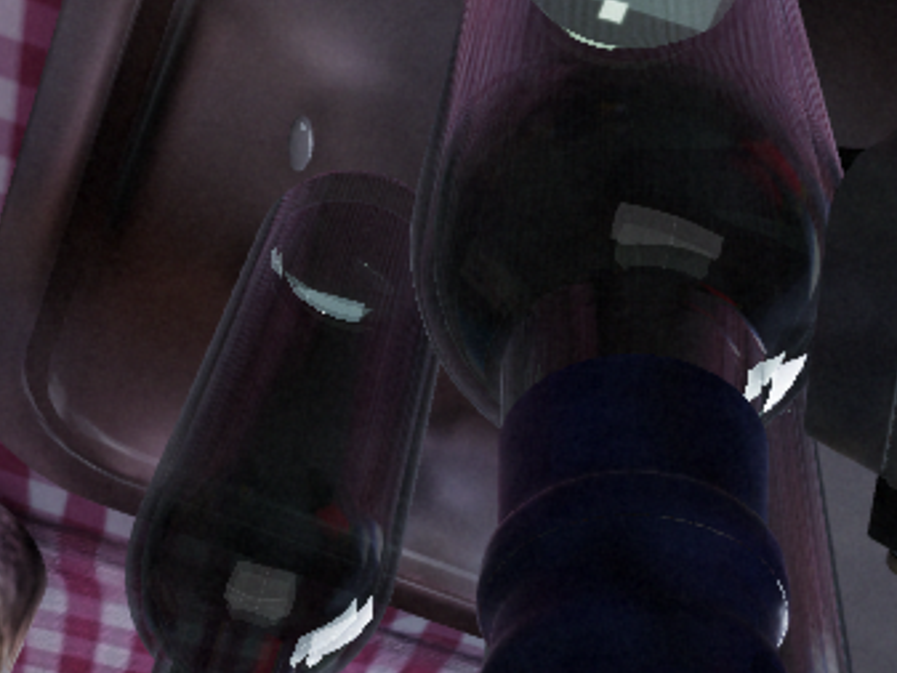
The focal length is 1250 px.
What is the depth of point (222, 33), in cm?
28.0
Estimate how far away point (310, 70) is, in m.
0.285
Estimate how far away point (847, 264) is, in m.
0.135
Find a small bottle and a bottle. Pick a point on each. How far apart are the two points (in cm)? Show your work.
Small bottle: at (267, 442), depth ≈ 22.3 cm
Bottle: at (632, 184), depth ≈ 14.2 cm
Gap across the image ≈ 7.3 cm
Depth gap = 22.3 − 14.2 = 8.1 cm
Total distance = √(gap across the image² + depth gap²) = √(7.3² + 8.1²) = 10.9 cm
